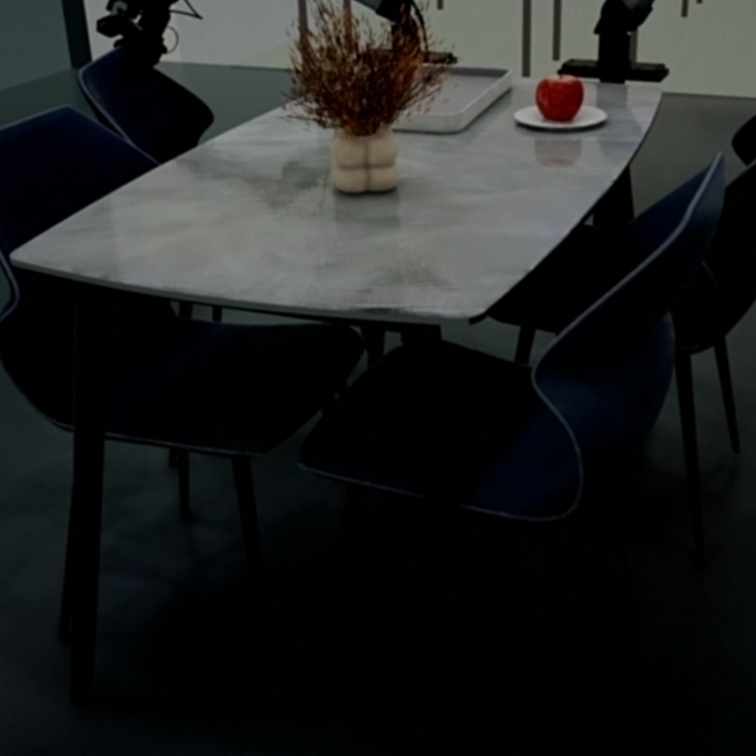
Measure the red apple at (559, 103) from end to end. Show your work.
Actual span ≈ 8.3 cm
Endpoints: (559, 74), (559, 122)
Span in pixels = 122 − 74 = 48 px
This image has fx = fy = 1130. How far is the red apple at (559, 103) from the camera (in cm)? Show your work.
Distance from the camera = focal length × actual span / span in pixels = 1130 × 8.3 / 48 = 195.4 cm
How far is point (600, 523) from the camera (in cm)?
210.6
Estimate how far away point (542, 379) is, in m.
1.279
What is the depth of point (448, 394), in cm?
163.1
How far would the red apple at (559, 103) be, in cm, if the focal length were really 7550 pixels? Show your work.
Distance from the camera = focal length × actual span / span in pixels = 7550 × 8.3 / 48 = 1305.5 cm
